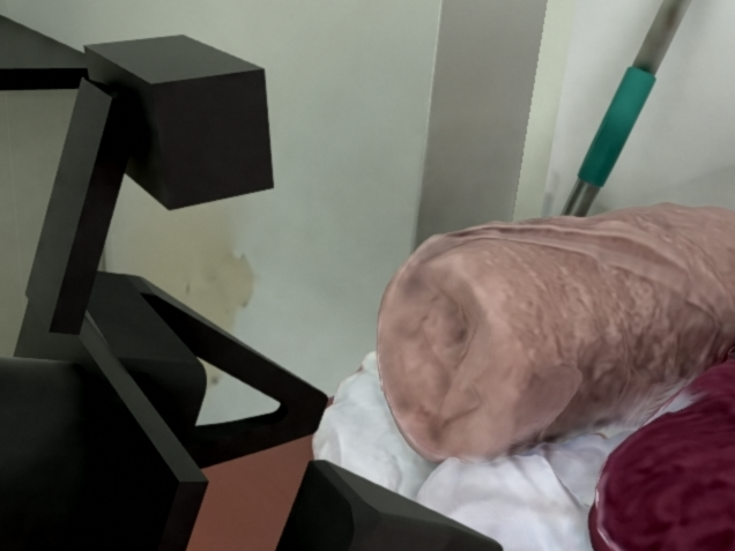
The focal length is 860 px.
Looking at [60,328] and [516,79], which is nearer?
[60,328]

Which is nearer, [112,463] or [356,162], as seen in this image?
[112,463]

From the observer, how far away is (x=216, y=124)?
0.164 m

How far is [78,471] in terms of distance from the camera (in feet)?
0.571

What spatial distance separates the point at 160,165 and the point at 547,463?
0.884 feet

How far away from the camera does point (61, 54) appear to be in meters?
1.359

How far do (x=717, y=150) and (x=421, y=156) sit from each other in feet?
0.856

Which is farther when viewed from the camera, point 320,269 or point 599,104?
point 320,269

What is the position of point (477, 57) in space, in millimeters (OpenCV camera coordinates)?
(101, -198, 776)

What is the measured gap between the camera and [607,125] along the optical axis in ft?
2.399

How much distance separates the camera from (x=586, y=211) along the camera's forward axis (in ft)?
2.471

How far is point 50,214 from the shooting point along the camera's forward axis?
0.598 feet

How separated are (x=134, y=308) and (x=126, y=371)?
0.047 meters

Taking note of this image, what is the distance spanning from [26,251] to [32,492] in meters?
1.280

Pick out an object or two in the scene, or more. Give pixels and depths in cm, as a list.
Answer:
- rolled pinkish-brown towel (622, 295): 41.0 cm

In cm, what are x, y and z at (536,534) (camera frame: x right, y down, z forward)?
(7.7, 11.8, 38.2)

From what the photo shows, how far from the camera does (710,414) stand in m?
0.313

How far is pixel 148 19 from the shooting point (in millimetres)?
1187
